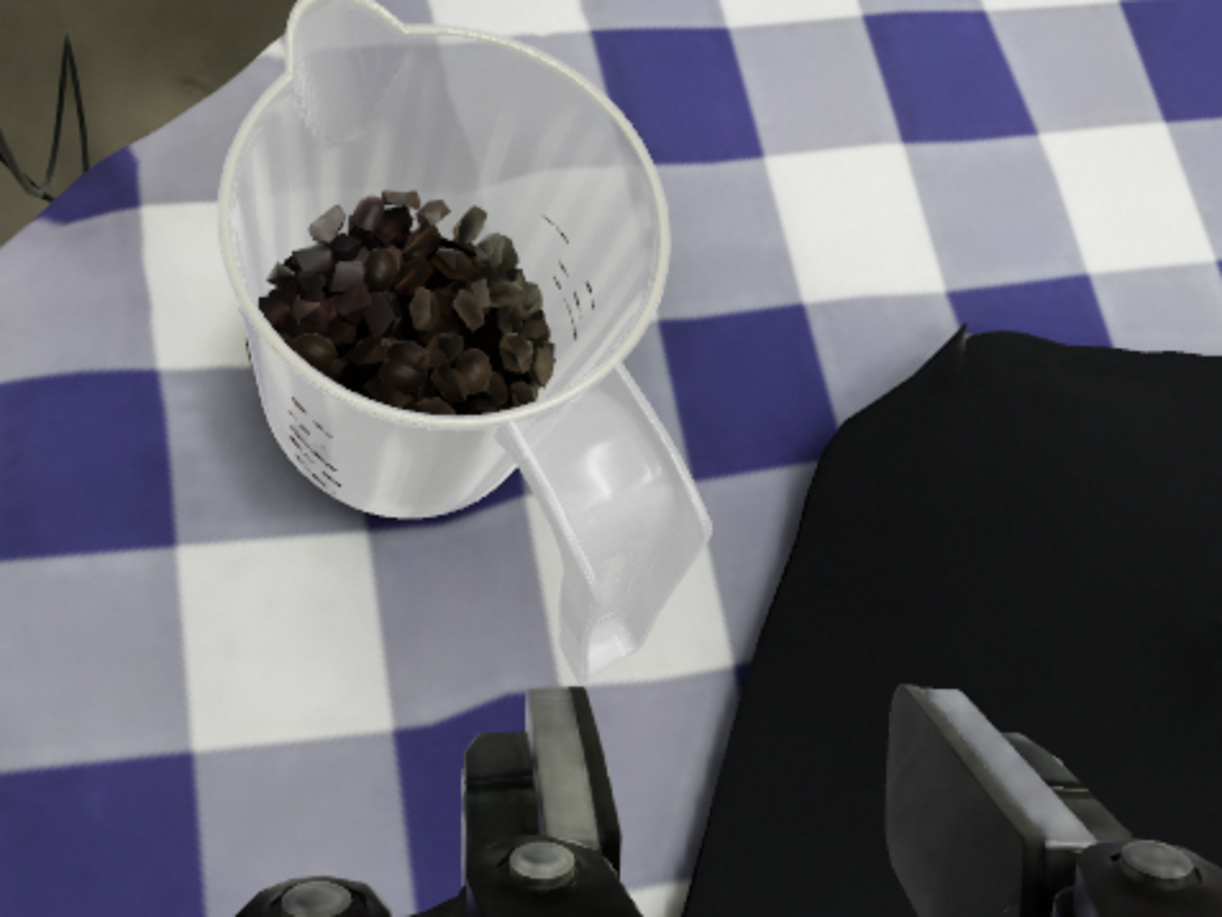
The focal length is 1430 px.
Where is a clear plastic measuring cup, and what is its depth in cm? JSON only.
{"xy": [367, 124], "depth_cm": 29.9}
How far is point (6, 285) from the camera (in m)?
0.34
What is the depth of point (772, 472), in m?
0.34
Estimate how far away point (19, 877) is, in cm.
28.6
